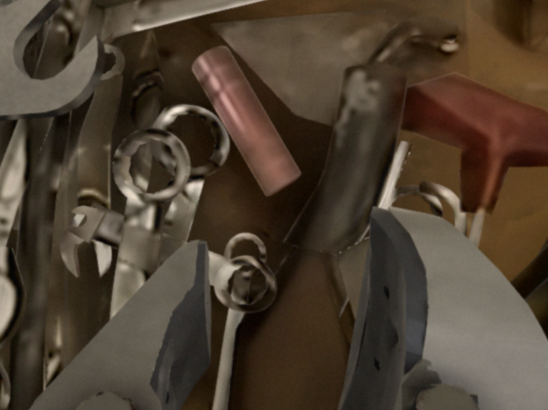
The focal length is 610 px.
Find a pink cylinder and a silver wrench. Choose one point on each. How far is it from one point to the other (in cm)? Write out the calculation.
Pink cylinder: pixel (232, 95), depth ≈ 25.6 cm
Silver wrench: pixel (185, 5), depth ≈ 27.5 cm
Gap in the image plane ≈ 5.0 cm
Depth gap = 27.5 − 25.6 = 1.9 cm
Total distance = √(gap in the image plane² + depth gap²) = √(5.0² + 1.9²) = 5.3 cm
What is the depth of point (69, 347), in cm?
24.9
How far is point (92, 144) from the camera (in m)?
0.259
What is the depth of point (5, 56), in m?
0.238
